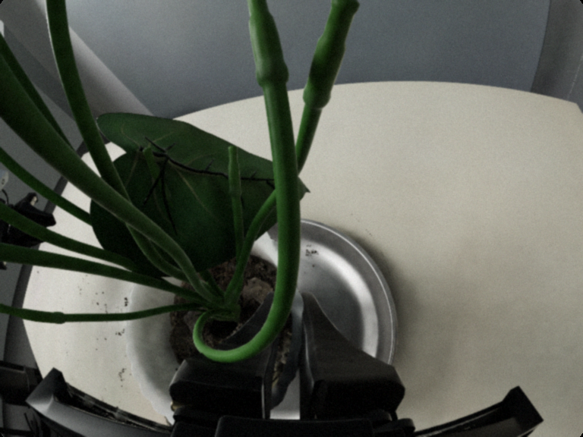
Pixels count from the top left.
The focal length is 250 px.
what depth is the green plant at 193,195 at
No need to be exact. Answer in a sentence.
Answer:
The camera sees the green plant at 193,195 at a depth of 9 centimeters.
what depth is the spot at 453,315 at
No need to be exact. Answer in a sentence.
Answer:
The camera sees the spot at 453,315 at a depth of 15 centimeters.
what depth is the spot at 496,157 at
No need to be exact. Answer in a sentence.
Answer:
The camera sees the spot at 496,157 at a depth of 19 centimeters.
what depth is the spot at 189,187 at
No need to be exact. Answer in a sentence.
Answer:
The camera sees the spot at 189,187 at a depth of 9 centimeters.
